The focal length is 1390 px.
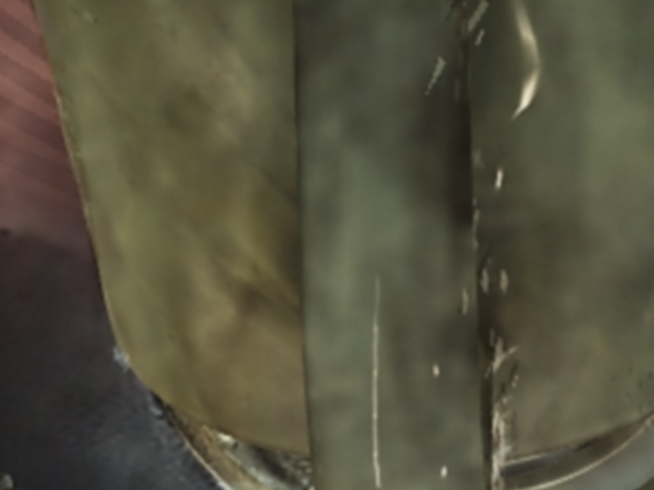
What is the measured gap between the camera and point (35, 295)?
253 millimetres

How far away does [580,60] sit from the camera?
5.13 inches

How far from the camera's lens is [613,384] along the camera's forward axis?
0.501 feet

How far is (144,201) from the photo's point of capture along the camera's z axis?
0.151m

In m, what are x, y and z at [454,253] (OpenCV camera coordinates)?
(0.010, 0.001, 0.104)

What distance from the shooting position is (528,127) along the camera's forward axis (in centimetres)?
13.2

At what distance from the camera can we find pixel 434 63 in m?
0.107

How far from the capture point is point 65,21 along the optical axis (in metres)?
0.147

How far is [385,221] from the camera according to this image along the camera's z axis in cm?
10.4

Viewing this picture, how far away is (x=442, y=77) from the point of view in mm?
107
